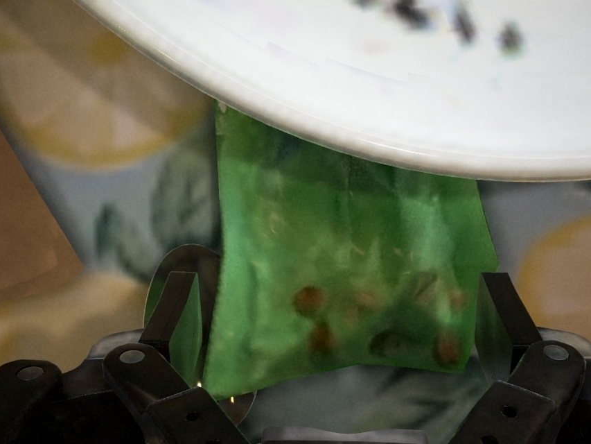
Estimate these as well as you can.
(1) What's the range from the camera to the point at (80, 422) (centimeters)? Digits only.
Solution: 16.1
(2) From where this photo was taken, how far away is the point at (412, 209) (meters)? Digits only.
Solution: 0.236
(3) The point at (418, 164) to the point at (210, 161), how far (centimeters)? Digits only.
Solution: 8.7
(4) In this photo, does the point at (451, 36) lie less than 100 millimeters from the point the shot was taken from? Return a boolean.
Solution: False
